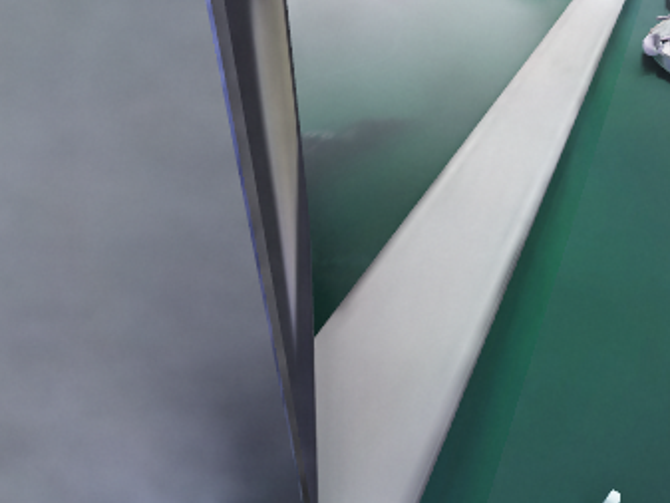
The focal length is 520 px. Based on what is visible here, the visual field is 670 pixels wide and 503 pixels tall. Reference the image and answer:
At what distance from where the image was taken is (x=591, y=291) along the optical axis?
0.616 ft

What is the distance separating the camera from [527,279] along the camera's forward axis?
0.593 ft

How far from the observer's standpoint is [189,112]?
4.3 cm

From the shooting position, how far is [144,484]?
7.6cm

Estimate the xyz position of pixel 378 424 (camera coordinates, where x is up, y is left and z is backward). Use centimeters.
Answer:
(-4.2, -1.1, -12.5)

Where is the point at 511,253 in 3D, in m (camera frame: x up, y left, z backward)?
(-0.001, -0.060, -0.174)

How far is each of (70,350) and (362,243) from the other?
13.3 cm

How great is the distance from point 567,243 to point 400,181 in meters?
0.073

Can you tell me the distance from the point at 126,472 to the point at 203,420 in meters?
0.016

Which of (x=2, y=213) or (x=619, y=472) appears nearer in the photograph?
(x=2, y=213)

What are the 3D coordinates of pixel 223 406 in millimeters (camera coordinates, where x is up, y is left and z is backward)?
(-20, 14, -66)

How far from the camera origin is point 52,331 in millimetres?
57

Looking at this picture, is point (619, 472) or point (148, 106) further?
point (619, 472)

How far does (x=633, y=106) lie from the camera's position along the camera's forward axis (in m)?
0.319

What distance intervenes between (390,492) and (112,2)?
105 millimetres

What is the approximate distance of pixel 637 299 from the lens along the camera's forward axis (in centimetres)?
18.3

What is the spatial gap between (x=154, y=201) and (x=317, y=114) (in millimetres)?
237

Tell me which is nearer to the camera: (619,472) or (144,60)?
(144,60)

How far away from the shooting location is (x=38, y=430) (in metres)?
0.067

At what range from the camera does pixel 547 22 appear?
0.393m

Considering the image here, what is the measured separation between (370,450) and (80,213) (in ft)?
0.304
